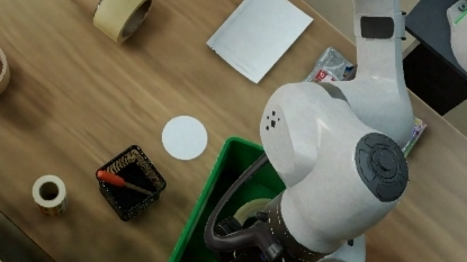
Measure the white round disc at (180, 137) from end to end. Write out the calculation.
Physical size ~ 7.2 cm
Edge pixels: (162, 137), (206, 137)
Size in pixels = 206 - 162 = 44 px
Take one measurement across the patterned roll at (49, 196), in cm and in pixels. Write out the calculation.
Physical size ~ 4.9 cm
Edge pixels: (32, 196), (67, 196)
Size in pixels = 67 - 32 = 35 px
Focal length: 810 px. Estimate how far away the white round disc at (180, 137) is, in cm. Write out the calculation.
Distance from the camera = focal length * physical size / size in pixels = 810 * 7.2 / 44 = 132.5 cm
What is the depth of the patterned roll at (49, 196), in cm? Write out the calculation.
Distance from the camera = focal length * physical size / size in pixels = 810 * 4.9 / 35 = 113.4 cm
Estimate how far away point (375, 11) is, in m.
0.90
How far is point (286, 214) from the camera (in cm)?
87.3
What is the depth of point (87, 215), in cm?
124.8
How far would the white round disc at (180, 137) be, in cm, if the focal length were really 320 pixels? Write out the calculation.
Distance from the camera = focal length * physical size / size in pixels = 320 * 7.2 / 44 = 52.4 cm
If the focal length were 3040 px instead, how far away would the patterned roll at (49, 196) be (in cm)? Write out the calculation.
Distance from the camera = focal length * physical size / size in pixels = 3040 * 4.9 / 35 = 425.6 cm
